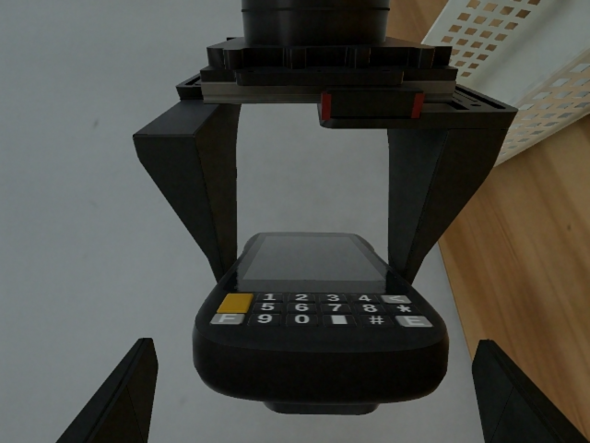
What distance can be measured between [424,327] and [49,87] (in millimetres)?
601

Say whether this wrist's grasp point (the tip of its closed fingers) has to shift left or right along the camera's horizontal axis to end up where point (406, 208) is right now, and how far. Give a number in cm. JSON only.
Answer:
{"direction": "right", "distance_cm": 4.1}

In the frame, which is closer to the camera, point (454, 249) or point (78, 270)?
point (78, 270)

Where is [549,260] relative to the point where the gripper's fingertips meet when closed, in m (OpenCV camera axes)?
(0.205, -0.011, 0.176)

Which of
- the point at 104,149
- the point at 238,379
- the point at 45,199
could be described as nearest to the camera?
the point at 238,379

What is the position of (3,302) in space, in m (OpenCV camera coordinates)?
(-0.302, 0.083, 0.335)

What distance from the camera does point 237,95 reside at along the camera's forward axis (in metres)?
0.10

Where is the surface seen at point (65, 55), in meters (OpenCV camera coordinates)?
(-0.361, -0.261, 0.510)

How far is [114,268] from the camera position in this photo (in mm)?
364

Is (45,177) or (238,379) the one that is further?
(45,177)

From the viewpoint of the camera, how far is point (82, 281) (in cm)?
35.3

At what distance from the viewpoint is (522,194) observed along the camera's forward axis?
0.971 ft

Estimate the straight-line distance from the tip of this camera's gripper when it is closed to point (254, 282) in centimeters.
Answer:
3.7

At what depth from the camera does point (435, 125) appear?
10.1cm

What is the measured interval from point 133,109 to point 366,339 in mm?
511

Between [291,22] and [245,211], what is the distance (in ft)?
1.05

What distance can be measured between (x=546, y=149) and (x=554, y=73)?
4.88 inches

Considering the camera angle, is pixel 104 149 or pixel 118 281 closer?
pixel 118 281

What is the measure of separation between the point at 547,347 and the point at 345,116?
0.956 ft

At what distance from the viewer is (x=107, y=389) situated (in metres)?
0.07

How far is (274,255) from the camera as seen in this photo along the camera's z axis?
15.5 cm

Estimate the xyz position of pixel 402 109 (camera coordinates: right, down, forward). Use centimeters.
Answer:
(3.3, -3.5, 10.0)

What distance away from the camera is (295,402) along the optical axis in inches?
2.90

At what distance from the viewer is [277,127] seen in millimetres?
490

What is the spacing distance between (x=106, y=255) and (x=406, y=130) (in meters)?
0.36

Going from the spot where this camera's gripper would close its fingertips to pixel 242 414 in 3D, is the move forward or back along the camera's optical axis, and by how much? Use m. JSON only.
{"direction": "forward", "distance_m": 0.221}

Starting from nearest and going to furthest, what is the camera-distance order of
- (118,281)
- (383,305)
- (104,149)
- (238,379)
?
(238,379)
(383,305)
(118,281)
(104,149)
